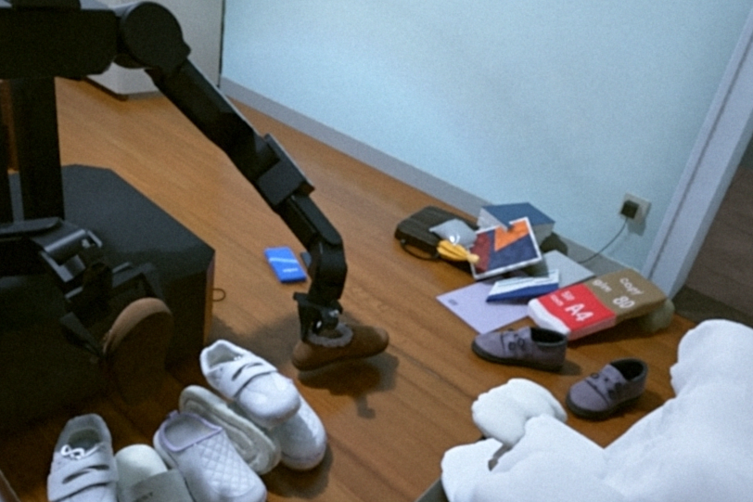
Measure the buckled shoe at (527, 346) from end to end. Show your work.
Physical size ≈ 24.1 cm
Opposite edges: (474, 338), (566, 353)
Size in the image = √((566 - 474)² + (353 - 338)²) = 93 px
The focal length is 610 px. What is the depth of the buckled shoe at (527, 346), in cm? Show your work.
Depth = focal length × physical size / size in the image = 610 × 24.1 / 93 = 158.1 cm
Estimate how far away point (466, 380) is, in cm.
152.7
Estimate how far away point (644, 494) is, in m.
0.407
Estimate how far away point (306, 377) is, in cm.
142.5
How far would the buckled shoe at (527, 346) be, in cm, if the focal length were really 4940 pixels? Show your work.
Depth = focal length × physical size / size in the image = 4940 × 24.1 / 93 = 1280.2 cm
